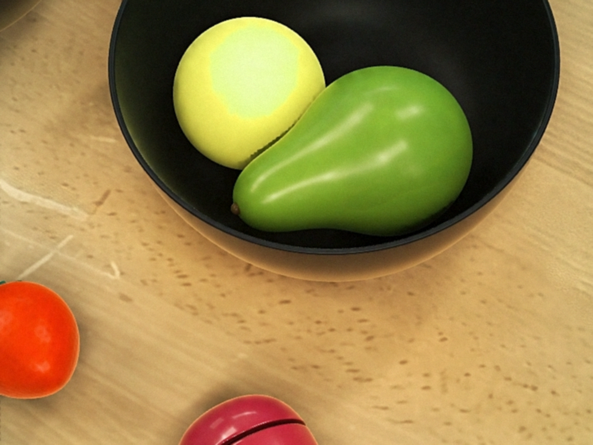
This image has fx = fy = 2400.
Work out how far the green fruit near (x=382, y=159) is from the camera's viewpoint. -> 888mm
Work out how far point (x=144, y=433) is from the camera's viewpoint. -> 908mm
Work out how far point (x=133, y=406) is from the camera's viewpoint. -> 913mm
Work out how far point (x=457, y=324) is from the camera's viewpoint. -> 923mm
